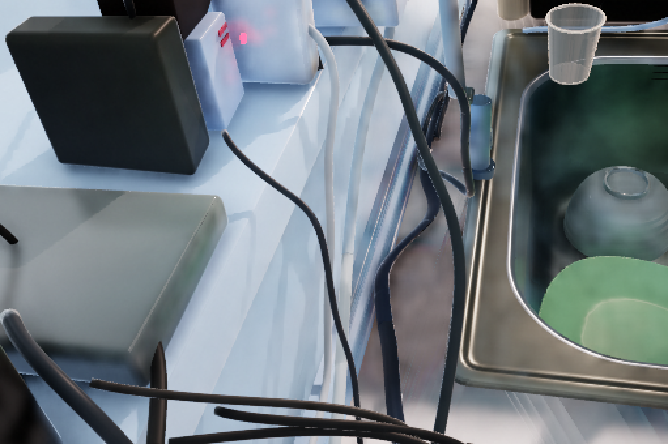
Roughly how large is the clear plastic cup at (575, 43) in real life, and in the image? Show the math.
Real span ~ 9.4 cm
Edges: (575, 4), (575, 84)
Apparent span = 84 - 4 = 80 px
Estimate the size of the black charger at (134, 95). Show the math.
Real span ~ 9.3 cm
Edges: (29, 95), (197, 95)
Apparent span = 197 - 29 = 168 px
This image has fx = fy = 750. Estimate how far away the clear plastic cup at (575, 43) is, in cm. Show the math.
Distance from the camera = focal length * real span / apparent span = 750 * 9.4 / 80 = 88.1 cm
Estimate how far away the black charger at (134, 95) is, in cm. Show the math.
Distance from the camera = focal length * real span / apparent span = 750 * 9.3 / 168 = 41.5 cm
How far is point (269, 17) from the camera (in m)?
0.457
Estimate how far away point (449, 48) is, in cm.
70.3
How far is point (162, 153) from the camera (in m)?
0.421
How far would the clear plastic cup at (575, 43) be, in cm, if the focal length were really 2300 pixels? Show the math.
Distance from the camera = focal length * real span / apparent span = 2300 * 9.4 / 80 = 270.2 cm
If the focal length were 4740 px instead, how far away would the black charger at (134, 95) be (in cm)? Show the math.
Distance from the camera = focal length * real span / apparent span = 4740 * 9.3 / 168 = 262.4 cm
